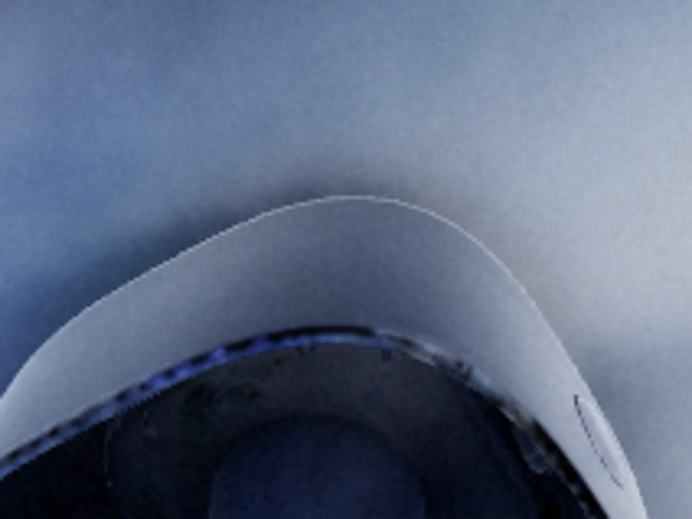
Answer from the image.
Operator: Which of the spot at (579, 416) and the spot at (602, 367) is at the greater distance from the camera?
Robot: The spot at (602, 367)
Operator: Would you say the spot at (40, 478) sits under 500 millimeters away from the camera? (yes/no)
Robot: Yes
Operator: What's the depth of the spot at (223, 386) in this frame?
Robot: Around 179 millimeters
